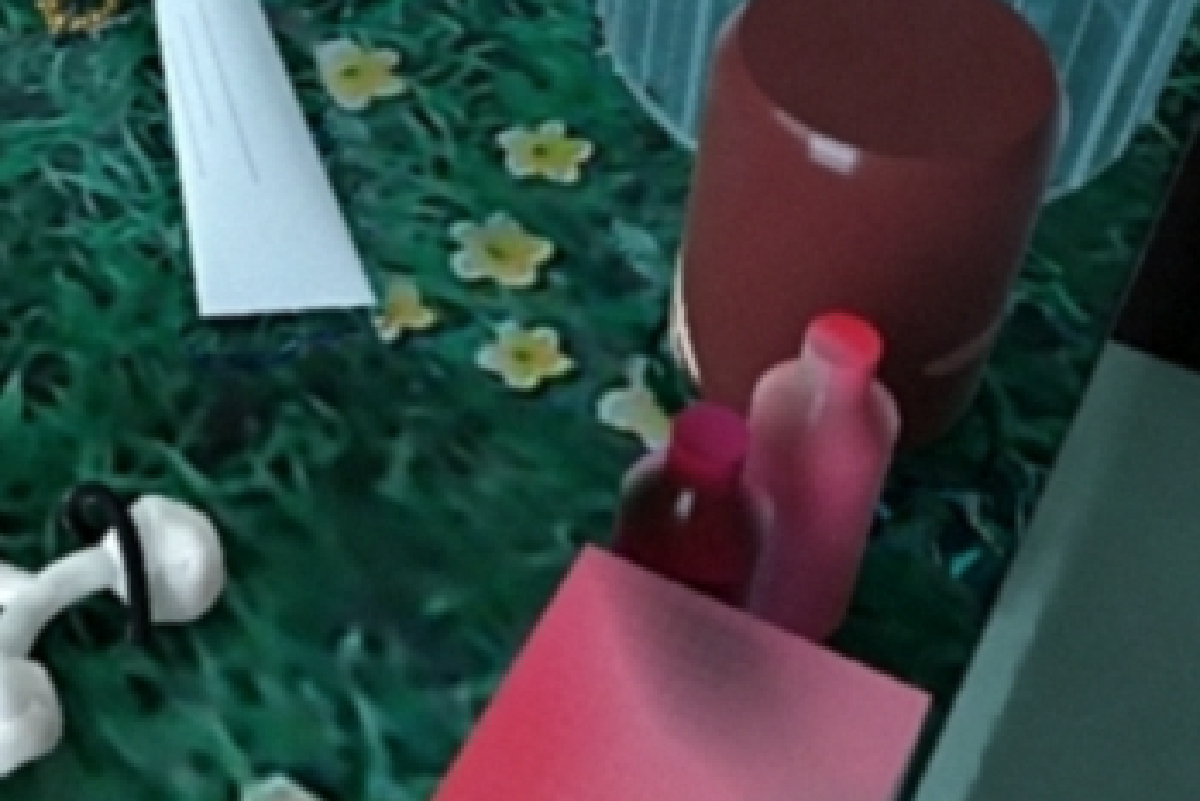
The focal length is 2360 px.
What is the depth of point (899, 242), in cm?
60.5
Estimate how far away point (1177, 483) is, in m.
1.651
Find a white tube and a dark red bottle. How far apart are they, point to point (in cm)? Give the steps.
White tube: at (249, 104), depth ≈ 73.7 cm
Dark red bottle: at (723, 531), depth ≈ 54.5 cm
Difference across the image ≈ 15.8 cm
Depth difference = 73.7 − 54.5 = 19.2 cm
Straight-line distance = √(difference across the image² + depth difference²) = √(15.8² + 19.2²) = 24.9 cm
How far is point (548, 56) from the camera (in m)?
0.799
